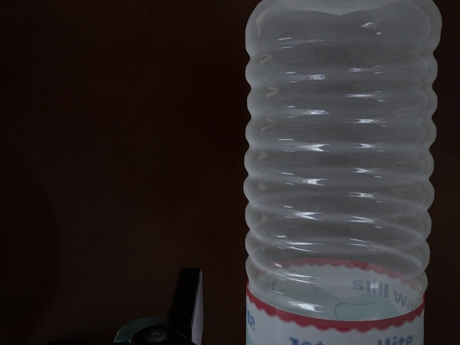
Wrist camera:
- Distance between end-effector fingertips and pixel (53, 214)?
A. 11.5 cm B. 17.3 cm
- A.
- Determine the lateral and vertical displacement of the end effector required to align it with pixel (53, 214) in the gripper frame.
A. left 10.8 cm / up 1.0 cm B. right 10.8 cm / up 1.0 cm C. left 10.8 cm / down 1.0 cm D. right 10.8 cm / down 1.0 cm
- A.
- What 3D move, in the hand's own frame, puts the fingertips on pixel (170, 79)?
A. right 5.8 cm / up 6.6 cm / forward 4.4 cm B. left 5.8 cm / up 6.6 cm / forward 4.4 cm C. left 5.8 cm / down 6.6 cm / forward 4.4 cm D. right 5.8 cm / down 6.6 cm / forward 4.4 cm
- B.
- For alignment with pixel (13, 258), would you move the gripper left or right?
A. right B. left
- B.
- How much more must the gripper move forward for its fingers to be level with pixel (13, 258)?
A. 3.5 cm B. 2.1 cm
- A.
